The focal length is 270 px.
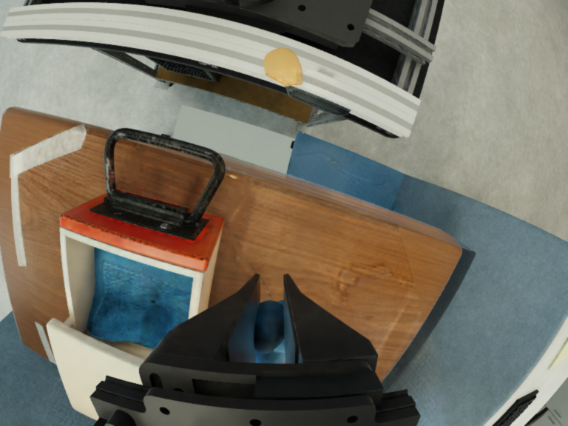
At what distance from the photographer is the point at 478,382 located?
216 mm

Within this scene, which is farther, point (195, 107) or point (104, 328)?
point (195, 107)

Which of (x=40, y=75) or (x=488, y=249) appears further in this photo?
(x=40, y=75)

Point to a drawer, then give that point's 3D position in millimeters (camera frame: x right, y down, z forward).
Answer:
(176, 225), at (-77, 9, 180)

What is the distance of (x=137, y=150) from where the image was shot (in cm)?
20.9

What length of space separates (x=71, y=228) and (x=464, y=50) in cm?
131.4

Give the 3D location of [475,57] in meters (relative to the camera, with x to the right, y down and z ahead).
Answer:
(0.831, -0.674, 0.799)

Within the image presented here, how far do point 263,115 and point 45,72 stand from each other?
97.2 centimetres

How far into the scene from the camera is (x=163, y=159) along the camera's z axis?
0.700 feet

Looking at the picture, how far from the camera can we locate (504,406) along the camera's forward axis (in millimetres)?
346

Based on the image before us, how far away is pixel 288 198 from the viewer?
232 mm

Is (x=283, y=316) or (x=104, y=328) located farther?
(x=104, y=328)

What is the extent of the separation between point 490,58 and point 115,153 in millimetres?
1399

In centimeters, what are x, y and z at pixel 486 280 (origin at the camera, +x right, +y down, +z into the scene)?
(24.4, 8.2, 24.9)

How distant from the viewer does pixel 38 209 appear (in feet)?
0.693

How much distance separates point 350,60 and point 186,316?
0.930 ft

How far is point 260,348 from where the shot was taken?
4.25 inches

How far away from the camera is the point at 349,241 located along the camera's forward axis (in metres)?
0.249
